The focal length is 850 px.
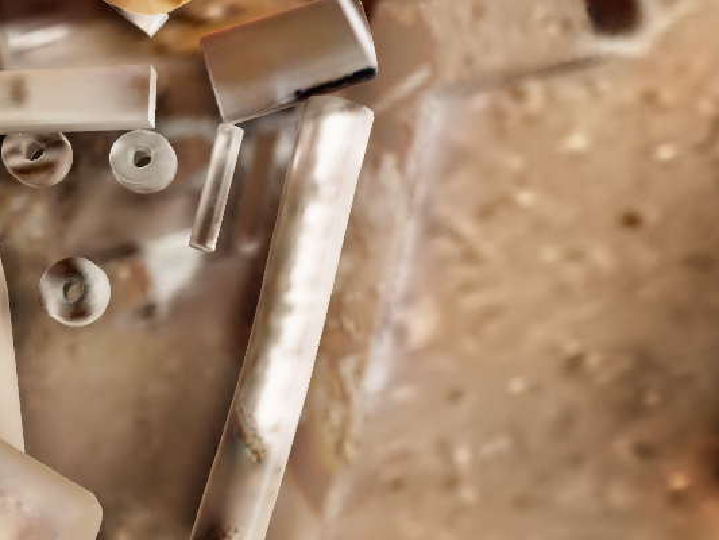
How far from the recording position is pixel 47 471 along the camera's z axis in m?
0.134

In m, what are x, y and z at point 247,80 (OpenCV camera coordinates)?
(-0.020, -0.034, 0.153)

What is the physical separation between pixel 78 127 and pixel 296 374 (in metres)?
0.059

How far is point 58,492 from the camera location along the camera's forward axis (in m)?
0.130

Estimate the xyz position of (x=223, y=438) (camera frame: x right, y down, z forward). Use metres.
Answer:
(-0.024, 0.030, 0.151)

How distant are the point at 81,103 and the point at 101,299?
35 mm

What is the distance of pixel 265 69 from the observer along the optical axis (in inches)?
6.03

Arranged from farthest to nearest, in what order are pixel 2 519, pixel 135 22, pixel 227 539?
pixel 135 22 > pixel 227 539 > pixel 2 519

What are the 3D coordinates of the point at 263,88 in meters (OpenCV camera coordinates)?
(-0.017, -0.033, 0.155)

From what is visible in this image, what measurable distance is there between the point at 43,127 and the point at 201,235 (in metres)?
0.034

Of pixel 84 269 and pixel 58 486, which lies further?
pixel 84 269

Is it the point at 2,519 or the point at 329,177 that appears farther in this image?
the point at 329,177

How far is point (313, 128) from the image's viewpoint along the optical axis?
15.6cm

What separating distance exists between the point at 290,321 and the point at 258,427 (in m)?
0.019

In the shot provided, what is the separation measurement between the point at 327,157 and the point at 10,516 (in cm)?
7.8

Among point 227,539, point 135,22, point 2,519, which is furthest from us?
point 135,22

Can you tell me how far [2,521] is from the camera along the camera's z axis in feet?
0.405

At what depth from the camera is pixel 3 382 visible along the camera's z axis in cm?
15.2

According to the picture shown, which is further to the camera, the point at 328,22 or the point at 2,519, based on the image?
the point at 328,22

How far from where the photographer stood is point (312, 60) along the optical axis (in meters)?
0.154

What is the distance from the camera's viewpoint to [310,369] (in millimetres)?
152

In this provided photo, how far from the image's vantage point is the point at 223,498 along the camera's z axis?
5.74 inches
